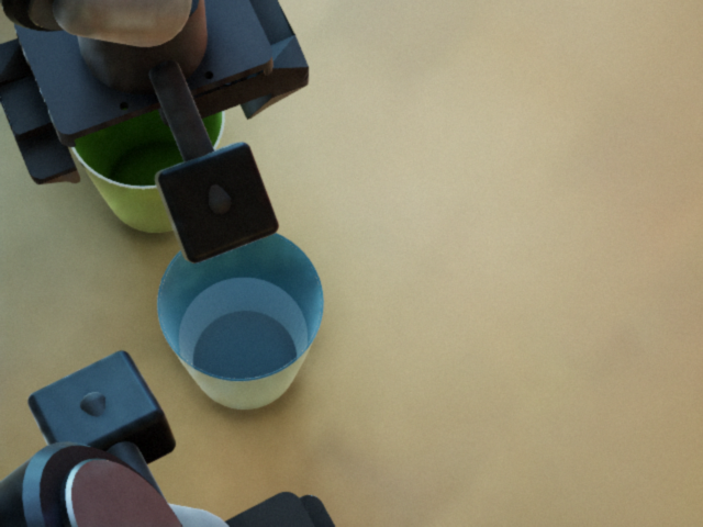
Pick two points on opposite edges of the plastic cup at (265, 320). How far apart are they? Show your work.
Actual size ≈ 7.8 cm
Endpoints: (165, 339), (323, 310)
Apparent size = √((323 - 165)² + (339 - 310)²) = 161 px
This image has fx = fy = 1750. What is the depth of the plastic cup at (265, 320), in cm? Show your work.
Depth = focal length × actual size / apparent size = 1750 × 7.8 / 161 = 84.8 cm
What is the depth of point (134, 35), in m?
0.699
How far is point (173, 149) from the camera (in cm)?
93.9
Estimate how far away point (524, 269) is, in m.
0.920
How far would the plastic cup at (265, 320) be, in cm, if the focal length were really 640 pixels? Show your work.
Depth = focal length × actual size / apparent size = 640 × 7.8 / 161 = 31.0 cm
